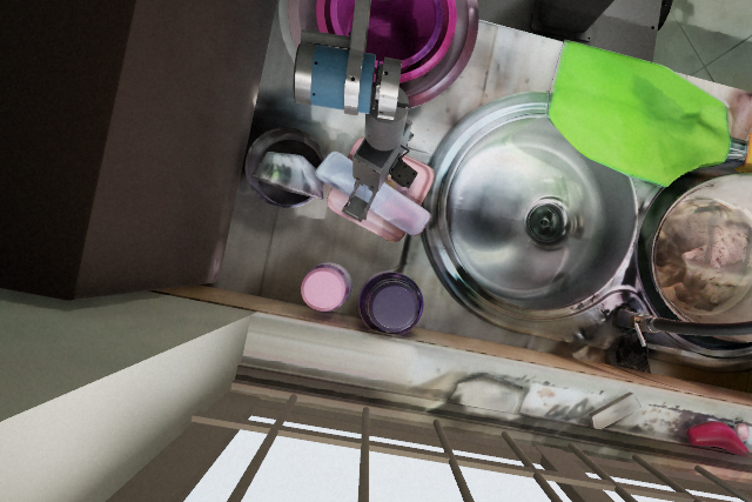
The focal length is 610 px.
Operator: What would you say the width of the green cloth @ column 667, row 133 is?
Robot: 218 mm
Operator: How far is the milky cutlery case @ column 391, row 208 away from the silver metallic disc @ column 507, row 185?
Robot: 348 mm
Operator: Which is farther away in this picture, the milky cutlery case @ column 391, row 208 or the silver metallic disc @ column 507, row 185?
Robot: the silver metallic disc
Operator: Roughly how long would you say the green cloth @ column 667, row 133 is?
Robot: 369 mm
